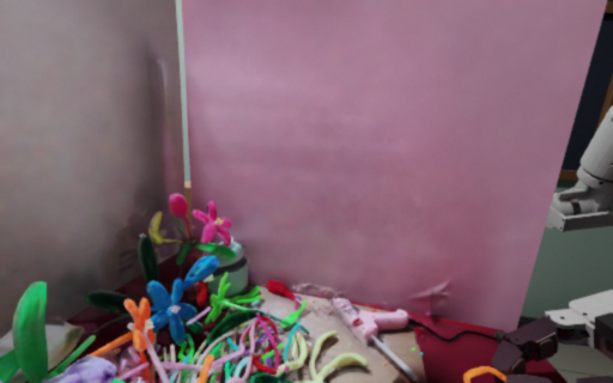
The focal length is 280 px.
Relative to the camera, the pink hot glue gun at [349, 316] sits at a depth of 484 mm.
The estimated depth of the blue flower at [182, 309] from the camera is 409 mm.
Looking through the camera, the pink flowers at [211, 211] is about 528 mm away.
